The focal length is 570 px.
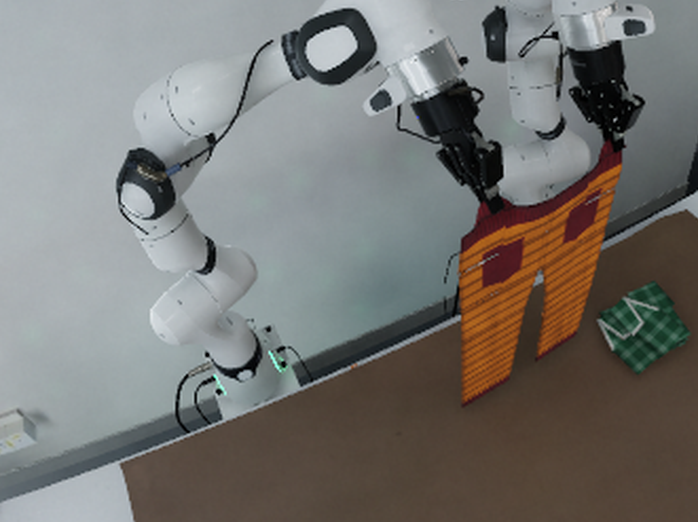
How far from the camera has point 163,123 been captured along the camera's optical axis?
2.582ft

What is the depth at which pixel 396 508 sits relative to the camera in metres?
1.005

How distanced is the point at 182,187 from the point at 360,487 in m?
0.644

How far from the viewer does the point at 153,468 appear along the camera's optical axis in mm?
1140

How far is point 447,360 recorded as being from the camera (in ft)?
3.973

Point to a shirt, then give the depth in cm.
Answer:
[650, 328], 111.3 cm

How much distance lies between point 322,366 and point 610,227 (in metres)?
1.365

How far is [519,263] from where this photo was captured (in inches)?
32.26

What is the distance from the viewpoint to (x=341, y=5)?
61.8 cm

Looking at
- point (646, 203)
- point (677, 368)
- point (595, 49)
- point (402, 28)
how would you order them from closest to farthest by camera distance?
point (402, 28) → point (595, 49) → point (677, 368) → point (646, 203)

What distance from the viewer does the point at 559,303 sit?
38.94 inches

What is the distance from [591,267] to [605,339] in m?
0.291

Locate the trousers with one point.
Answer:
(567, 263)

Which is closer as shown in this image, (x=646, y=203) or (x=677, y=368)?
(x=677, y=368)

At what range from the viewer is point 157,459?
115.3 cm

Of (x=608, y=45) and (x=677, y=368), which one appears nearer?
(x=608, y=45)

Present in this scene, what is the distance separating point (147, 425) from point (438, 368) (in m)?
1.306

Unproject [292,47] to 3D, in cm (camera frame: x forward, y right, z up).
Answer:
(78.0, -8.6, 30.6)

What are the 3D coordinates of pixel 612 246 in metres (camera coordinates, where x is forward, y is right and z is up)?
(1.334, 0.666, 0.030)
